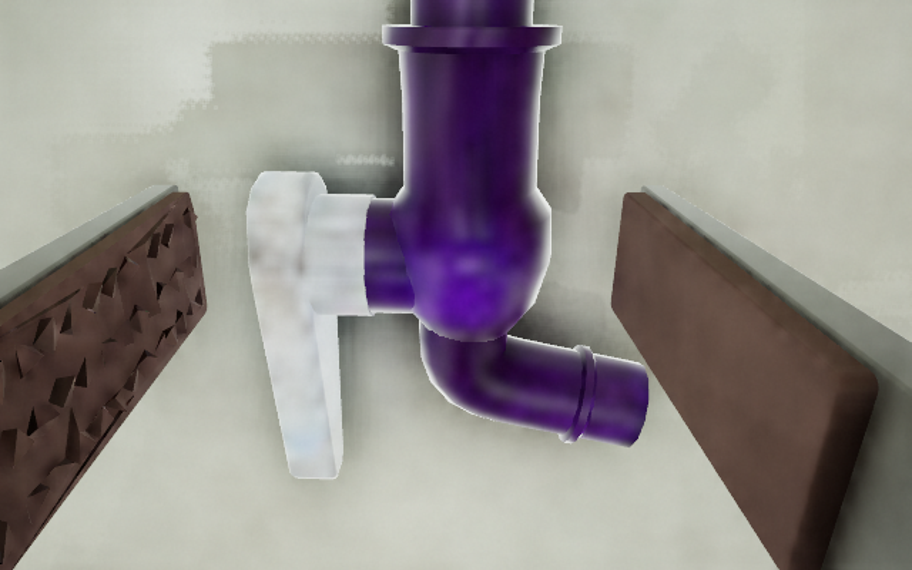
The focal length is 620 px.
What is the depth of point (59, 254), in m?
0.064
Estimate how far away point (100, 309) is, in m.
0.066
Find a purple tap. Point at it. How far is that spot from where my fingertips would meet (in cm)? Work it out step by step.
Where the fingertips would meet: pixel (414, 251), depth ≈ 9.7 cm
Purple tap: pixel (358, 250), depth ≈ 10.1 cm
Ahead = object depth - fingertip depth = 10.1 - 9.7 = 0.4 cm
Right of the fingertips ≈ -0.9 cm
Down from the fingertips ≈ 0.0 cm
Distance = √(ahead² + right² + down²) = √(0.4² + (-0.9)² + 0.0²) = 1.0 cm
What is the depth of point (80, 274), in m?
0.063
